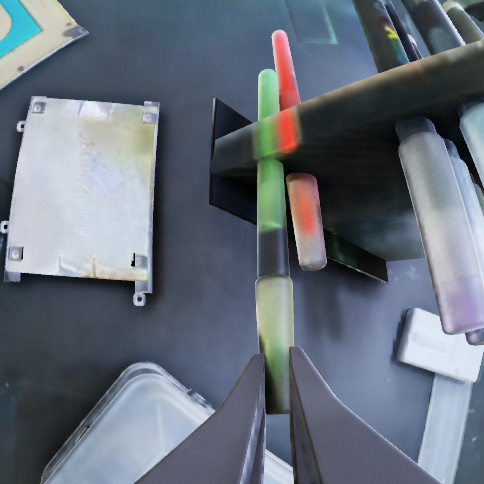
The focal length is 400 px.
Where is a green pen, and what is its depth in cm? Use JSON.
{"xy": [277, 314], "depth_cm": 11.2}
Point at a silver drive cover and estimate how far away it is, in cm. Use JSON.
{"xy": [62, 192], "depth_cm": 17.5}
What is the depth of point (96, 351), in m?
0.18
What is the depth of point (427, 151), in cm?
9.5
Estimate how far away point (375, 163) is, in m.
0.13
